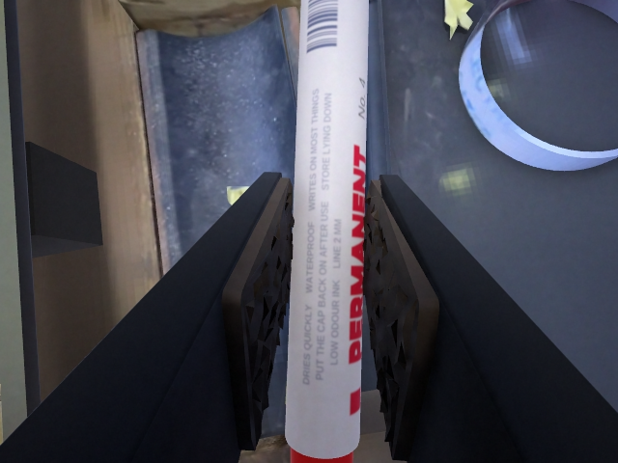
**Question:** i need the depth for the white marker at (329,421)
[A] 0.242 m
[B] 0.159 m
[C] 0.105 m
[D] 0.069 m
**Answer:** [D]

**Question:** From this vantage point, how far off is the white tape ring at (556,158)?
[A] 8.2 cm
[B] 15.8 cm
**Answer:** [B]

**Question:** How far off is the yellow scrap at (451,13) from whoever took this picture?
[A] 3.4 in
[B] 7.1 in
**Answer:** [B]

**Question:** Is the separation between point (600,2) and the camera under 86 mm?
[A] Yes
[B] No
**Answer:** [B]

